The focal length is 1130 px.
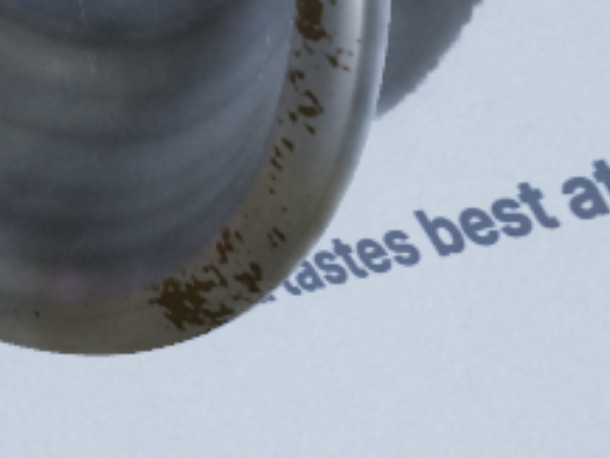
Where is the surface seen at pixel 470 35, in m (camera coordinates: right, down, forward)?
(0.027, -0.032, 0.184)

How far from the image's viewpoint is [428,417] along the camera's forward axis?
246 millimetres

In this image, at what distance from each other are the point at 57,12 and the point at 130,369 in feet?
0.35

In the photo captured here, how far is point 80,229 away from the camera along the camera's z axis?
20.3 cm

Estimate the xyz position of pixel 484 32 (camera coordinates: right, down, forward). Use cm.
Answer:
(2.9, -3.2, 18.2)

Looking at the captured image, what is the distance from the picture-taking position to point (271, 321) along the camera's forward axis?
254mm

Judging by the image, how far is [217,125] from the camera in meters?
0.19

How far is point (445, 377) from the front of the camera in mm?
236

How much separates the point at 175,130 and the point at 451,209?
5.2 cm

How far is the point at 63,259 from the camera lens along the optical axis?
0.20 metres

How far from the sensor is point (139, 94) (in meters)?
0.21

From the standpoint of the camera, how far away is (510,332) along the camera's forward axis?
219 mm

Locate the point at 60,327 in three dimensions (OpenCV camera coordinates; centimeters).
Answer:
(-4.2, 1.7, 19.6)

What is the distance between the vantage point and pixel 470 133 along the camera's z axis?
19.6 cm
